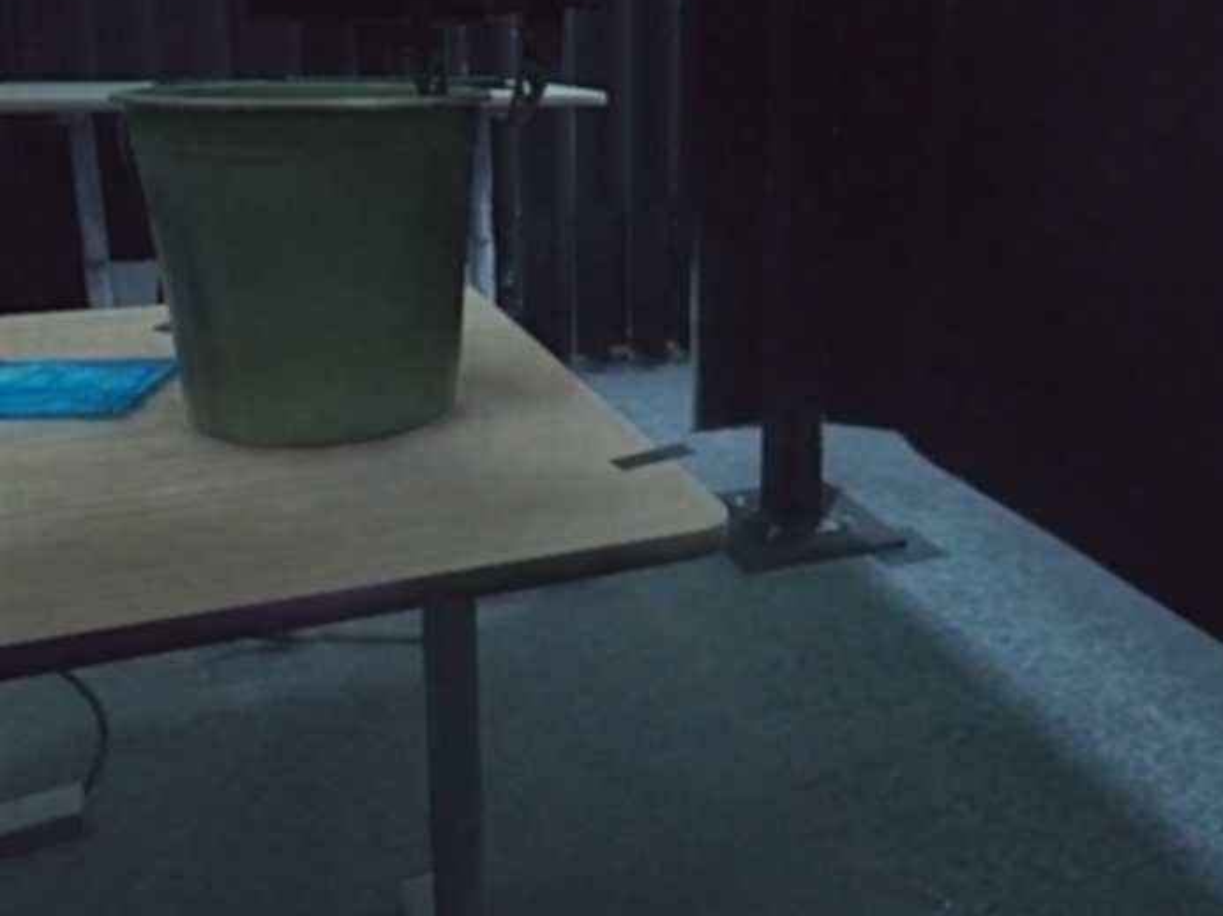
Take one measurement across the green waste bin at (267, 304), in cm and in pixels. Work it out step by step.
Real size ≈ 17.1 cm
Edge pixels: (158, 266), (465, 266)
Size in pixels = 465 - 158 = 307 px
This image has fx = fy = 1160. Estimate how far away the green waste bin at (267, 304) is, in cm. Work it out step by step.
Depth = focal length * real size / size in pixels = 1160 * 17.1 / 307 = 64.6 cm
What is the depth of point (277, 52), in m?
2.451
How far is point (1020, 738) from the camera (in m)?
1.418
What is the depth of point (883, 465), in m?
2.319
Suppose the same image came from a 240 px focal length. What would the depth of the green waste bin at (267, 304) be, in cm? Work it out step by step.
Depth = focal length * real size / size in pixels = 240 * 17.1 / 307 = 13.4 cm
